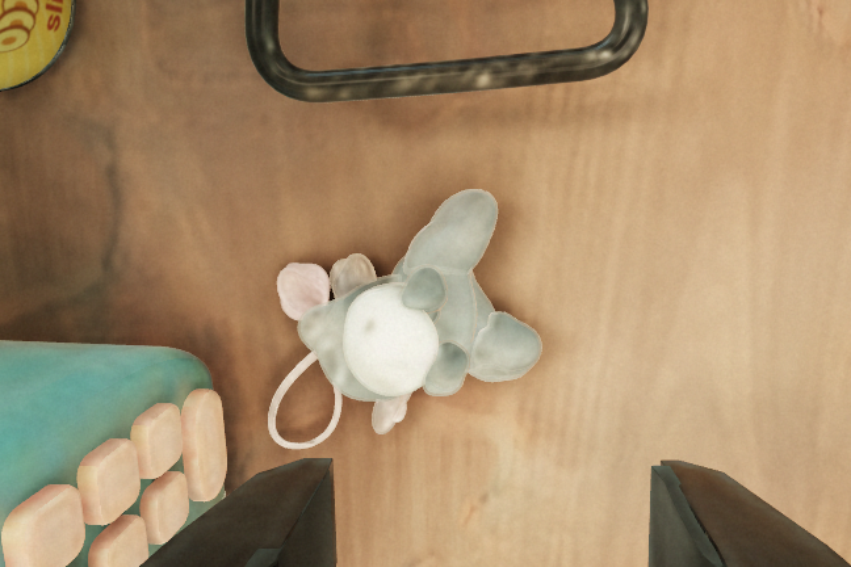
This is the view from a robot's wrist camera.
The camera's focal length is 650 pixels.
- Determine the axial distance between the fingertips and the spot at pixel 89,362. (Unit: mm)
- Moving straight along its axis, the tool tip reaches the level of the spot at pixel 89,362 after 66 mm.
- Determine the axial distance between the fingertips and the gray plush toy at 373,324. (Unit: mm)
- Moving straight along its axis, the tool tip reaches the level of the gray plush toy at 373,324 after 73 mm.
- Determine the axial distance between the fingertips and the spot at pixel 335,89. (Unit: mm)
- Moving straight along its axis, the tool tip reaches the level of the spot at pixel 335,89 after 64 mm.
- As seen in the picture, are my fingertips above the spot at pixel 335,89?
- No.
